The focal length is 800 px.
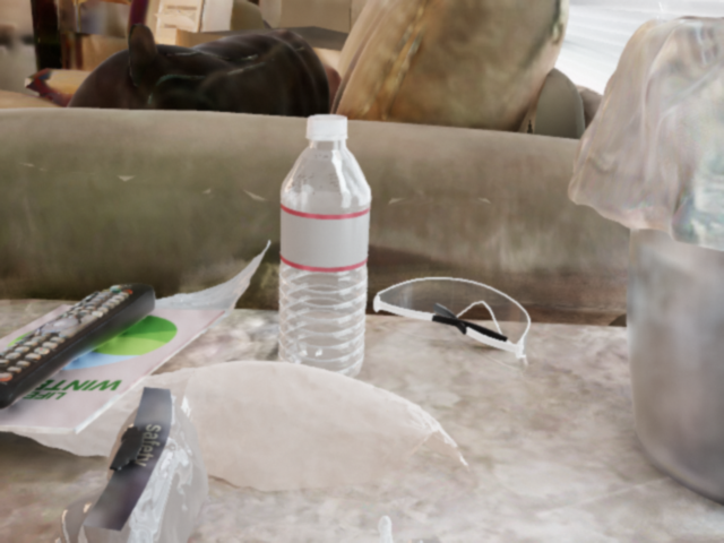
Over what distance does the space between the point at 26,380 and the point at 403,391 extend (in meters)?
0.257

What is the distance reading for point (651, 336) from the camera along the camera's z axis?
1.576ft

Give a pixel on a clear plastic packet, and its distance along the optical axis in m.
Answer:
[169,482], 0.408 m

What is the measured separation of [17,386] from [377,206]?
338mm

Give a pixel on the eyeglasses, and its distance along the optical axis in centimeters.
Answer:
(406, 300), 71.4 centimeters

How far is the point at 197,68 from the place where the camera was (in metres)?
0.974

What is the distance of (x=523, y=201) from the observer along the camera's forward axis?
0.725 meters

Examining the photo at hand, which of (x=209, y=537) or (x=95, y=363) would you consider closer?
(x=209, y=537)

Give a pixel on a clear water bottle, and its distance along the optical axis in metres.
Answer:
(332, 251), 0.549 metres

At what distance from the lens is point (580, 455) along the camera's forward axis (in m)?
0.521

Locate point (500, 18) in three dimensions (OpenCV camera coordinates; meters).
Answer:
(0.139, -0.254, 0.808)

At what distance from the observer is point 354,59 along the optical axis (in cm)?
155.6

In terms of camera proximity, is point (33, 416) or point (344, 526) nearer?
point (344, 526)

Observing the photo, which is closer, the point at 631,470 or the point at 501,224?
the point at 631,470

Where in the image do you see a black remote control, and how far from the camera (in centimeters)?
(105,318), 58.9 centimeters

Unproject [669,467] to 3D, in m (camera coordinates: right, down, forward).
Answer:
(0.191, 0.122, 0.500)

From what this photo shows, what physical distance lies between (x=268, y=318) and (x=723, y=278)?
1.299ft

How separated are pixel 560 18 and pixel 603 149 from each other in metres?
0.404

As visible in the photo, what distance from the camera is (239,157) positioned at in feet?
2.407

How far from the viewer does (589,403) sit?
58.8 centimetres

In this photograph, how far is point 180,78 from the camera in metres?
0.942
